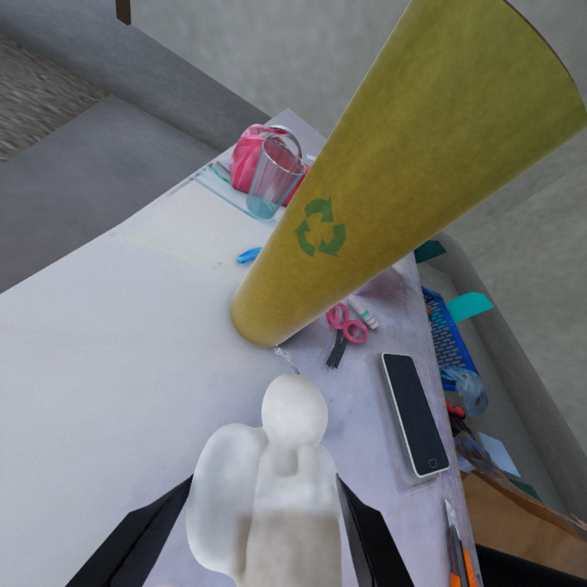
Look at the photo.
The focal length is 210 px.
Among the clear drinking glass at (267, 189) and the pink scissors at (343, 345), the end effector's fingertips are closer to the pink scissors.
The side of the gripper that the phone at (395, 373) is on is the right.
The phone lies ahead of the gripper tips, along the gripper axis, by 21.5 cm.
